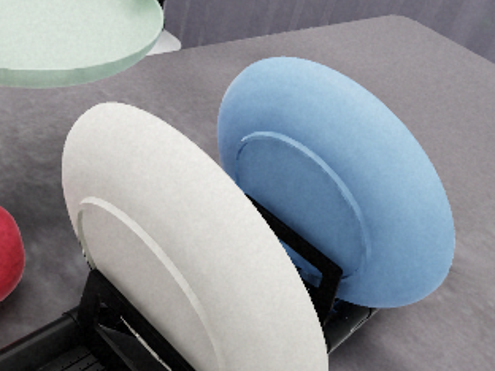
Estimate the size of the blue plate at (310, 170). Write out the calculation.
Actual size ≈ 18.5 cm
Edge pixels: (243, 69), (438, 286)
Apparent size = √((438 − 243)² + (286 − 69)²) = 292 px
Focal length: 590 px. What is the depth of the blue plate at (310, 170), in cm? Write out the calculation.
Distance from the camera = focal length × actual size ÷ apparent size = 590 × 18.5 ÷ 292 = 37.4 cm
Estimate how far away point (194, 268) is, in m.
0.254
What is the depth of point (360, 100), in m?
0.334
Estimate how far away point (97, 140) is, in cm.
28.2
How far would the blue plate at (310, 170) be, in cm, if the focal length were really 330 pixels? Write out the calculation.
Distance from the camera = focal length × actual size ÷ apparent size = 330 × 18.5 ÷ 292 = 20.9 cm
